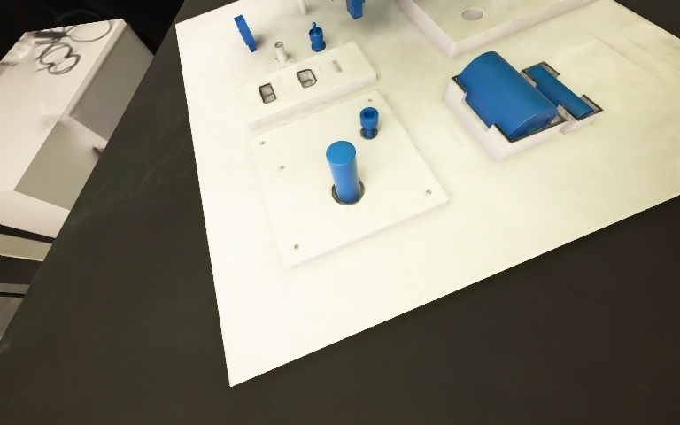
the depth at pixel <108, 422>?
Answer:
Around 14.1 cm
From this vantage point, how far off is the large blue cylinder at <499, 82>?
Answer:
Around 15.2 cm
How far back from the lens is the blue peg at <347, 181>?
Answer:
Around 13.7 cm
Give the depth of the thin blue cylinder at <546, 80> relative to the camera.
Answer:
Around 17.0 cm
Please tell me the depth of the small blue fastener at <366, 117> as seen from the camera.
Answer:
Around 16.7 cm
I need to know: is the small blue block at <247, 37> over 14 cm from the camera?
Answer:
Yes
